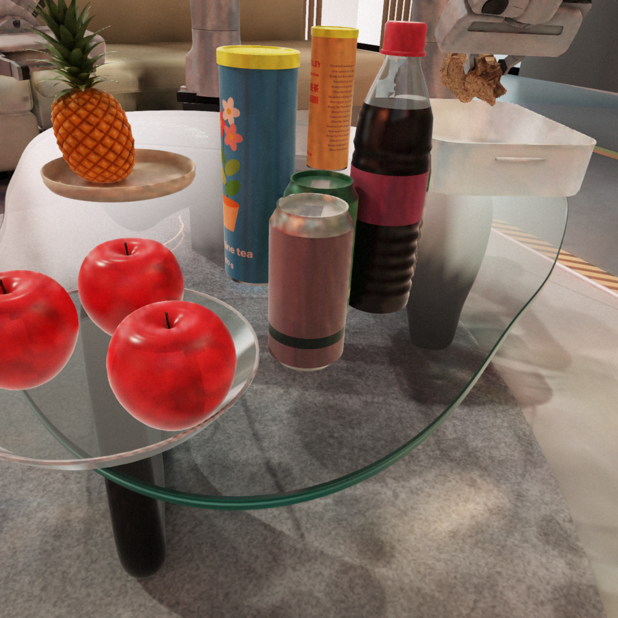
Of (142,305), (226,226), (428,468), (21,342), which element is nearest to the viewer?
(21,342)

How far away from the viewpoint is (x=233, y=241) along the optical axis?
1.680ft

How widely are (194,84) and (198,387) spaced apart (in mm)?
1178

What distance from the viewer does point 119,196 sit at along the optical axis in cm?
69.4

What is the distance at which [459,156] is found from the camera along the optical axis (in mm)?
753

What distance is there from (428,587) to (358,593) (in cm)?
8.8

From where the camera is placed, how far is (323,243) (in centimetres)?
35.7

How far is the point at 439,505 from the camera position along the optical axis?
800 mm

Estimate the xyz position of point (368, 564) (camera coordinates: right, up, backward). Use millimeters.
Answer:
(75, -325, -713)

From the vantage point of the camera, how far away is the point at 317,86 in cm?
81.5

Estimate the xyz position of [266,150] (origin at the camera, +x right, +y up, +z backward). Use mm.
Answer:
(-35, 131, -465)

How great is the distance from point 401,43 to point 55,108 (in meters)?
0.49

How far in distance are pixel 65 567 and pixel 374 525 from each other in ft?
1.30

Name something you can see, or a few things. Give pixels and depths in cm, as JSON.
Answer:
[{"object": "pinkish brown can", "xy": [320, 247], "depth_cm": 35.8}, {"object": "red apple", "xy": [178, 351], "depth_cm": 30.6}, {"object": "blue tea caddy", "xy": [252, 145], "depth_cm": 46.2}]

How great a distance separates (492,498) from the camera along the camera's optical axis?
81.7cm

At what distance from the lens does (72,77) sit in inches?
26.69

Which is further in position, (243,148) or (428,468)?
(428,468)

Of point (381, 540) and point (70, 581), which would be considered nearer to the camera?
point (70, 581)
